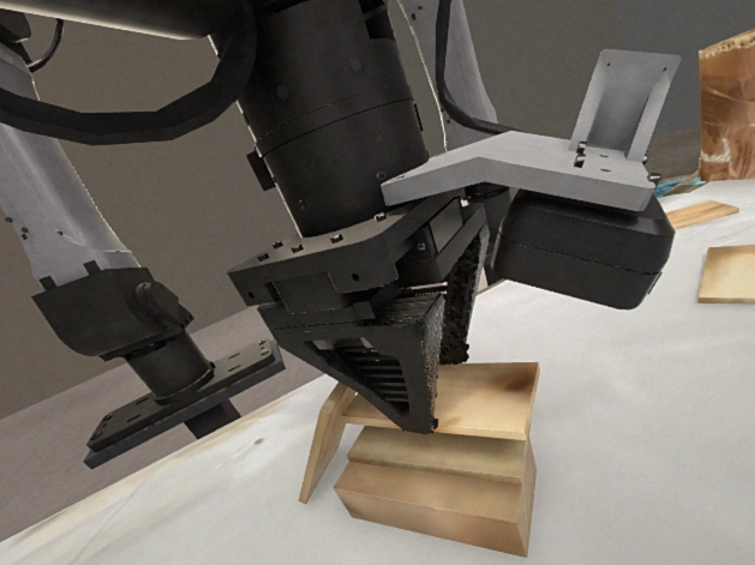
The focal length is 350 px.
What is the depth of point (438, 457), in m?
0.18
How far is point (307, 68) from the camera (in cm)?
9.5
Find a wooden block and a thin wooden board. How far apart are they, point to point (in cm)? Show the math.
Wooden block: pixel (376, 490), depth: about 18.3 cm
Thin wooden board: pixel (499, 395), depth: about 16.3 cm
Difference across the image: about 8.0 cm
Depth difference = 18.3 - 16.3 = 2.0 cm
Distance = sqrt(difference across the image^2 + depth difference^2) = sqrt(8.0^2 + 2.0^2) = 8.2 cm
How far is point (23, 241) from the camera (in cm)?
29.5
